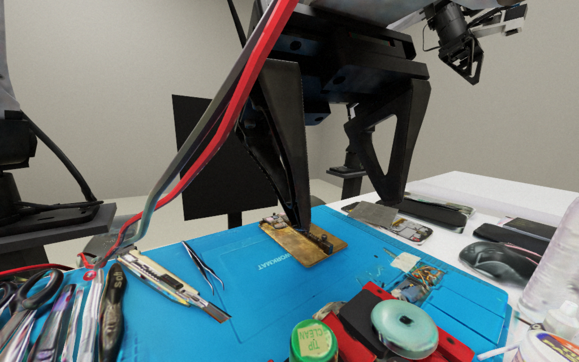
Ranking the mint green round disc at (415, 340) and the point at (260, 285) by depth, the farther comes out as the point at (260, 285).
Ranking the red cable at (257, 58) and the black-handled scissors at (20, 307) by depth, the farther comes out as the black-handled scissors.
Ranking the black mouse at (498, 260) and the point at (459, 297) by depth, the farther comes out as the black mouse at (498, 260).
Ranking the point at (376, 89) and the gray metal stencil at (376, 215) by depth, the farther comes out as the gray metal stencil at (376, 215).
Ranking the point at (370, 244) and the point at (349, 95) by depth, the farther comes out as the point at (370, 244).
